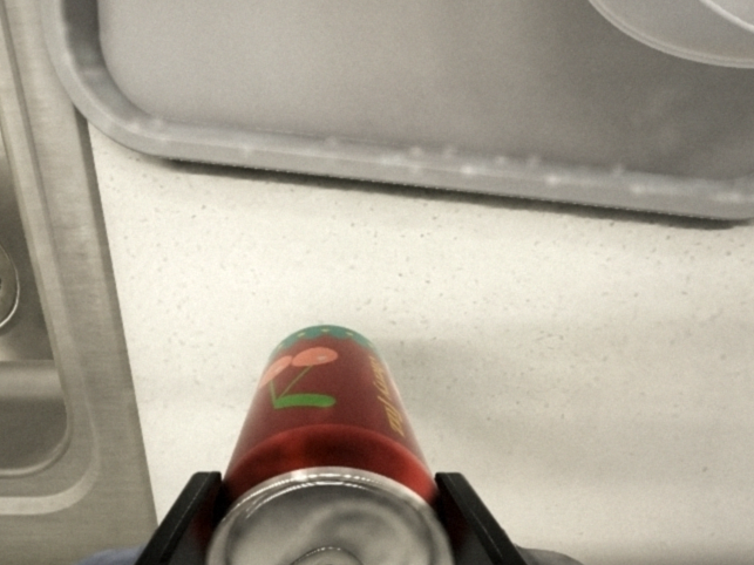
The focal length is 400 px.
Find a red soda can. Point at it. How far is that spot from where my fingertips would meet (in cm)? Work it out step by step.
Where the fingertips would meet: pixel (328, 497), depth ≈ 10.5 cm
Red soda can: pixel (330, 476), depth ≈ 7.6 cm
Forward = object depth - fingertip depth = 7.6 - 10.5 = -2.9 cm
Right of the fingertips ≈ 0.0 cm
Down from the fingertips ≈ -1.7 cm
Total distance = √(forward² + right² + down²) = √((-2.9)² + 0.0² + (-1.7)²) = 3.4 cm
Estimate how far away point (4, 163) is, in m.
0.343
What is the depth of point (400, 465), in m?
0.086
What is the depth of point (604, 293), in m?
0.242
